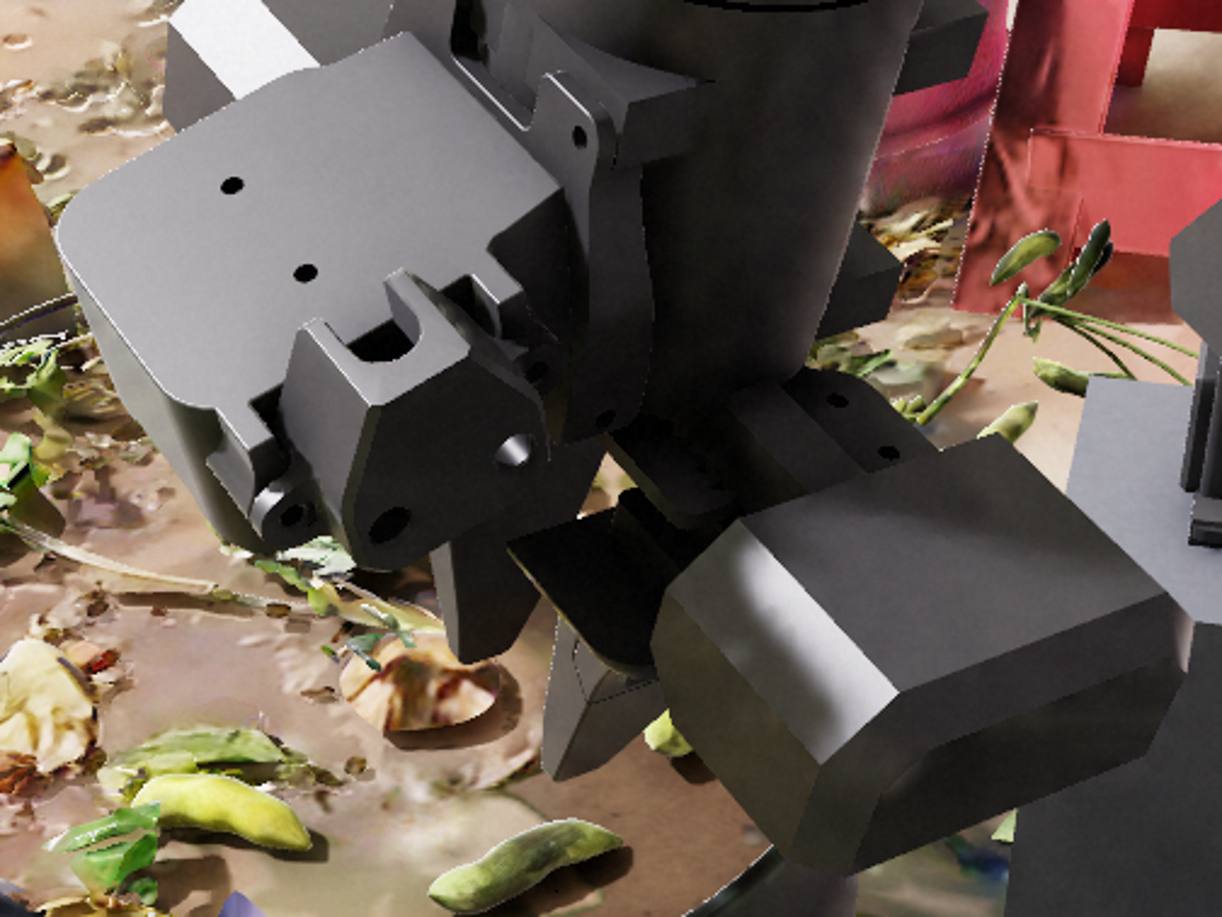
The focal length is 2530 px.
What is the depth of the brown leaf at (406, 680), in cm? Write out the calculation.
True size: about 3.3 cm
Edge pixels: (339, 685), (499, 674)
Size in pixels = sqrt((499 - 339)^2 + (685 - 674)^2) = 160 px
Distance from the camera = focal length * true size / size in pixels = 2530 * 3.3 / 160 = 52.2 cm
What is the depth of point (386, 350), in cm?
31.7
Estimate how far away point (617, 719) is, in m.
0.407
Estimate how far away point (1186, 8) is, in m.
1.451
